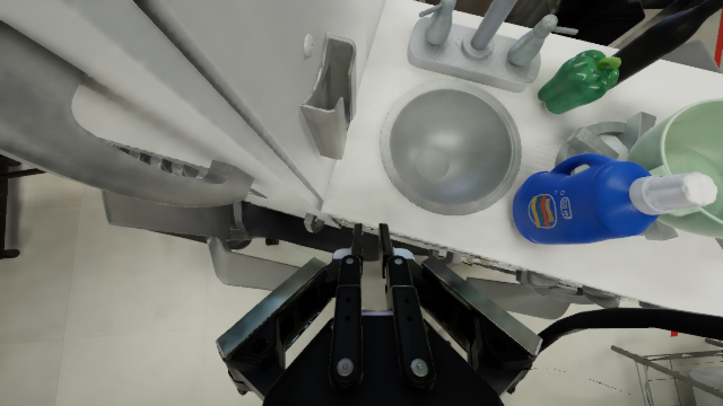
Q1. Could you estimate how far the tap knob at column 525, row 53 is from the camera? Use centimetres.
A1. 24.4

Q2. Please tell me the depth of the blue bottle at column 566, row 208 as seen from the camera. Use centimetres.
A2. 18.3

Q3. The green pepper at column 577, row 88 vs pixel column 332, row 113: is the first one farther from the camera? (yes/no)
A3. Yes

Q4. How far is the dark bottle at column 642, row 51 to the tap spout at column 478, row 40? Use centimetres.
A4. 15.6

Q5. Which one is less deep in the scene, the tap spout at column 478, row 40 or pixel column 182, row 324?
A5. tap spout at column 478, row 40

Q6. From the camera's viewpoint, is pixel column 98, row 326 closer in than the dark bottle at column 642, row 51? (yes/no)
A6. No

